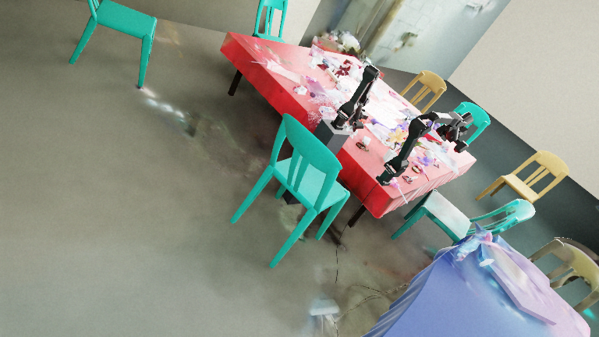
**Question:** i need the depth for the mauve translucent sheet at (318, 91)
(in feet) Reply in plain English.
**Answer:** The mauve translucent sheet at (318, 91) sits about 8.7 ft away.

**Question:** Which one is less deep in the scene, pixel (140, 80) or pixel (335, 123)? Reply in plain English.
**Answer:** Should be pixel (335, 123).

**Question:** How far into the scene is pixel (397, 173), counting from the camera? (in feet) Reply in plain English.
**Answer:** It's roughly 6.0 ft from the lens.

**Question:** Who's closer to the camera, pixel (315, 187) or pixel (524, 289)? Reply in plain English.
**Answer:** Should be pixel (524, 289).

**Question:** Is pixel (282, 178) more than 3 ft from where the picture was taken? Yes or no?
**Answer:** yes

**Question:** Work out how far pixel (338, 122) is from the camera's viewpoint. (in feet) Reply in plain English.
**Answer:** It's roughly 6.9 ft from the lens.

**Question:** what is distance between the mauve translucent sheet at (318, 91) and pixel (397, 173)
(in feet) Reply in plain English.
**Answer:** Looks like 3.6 ft.

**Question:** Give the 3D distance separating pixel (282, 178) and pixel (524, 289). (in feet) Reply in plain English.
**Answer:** The distance is about 4.0 ft.

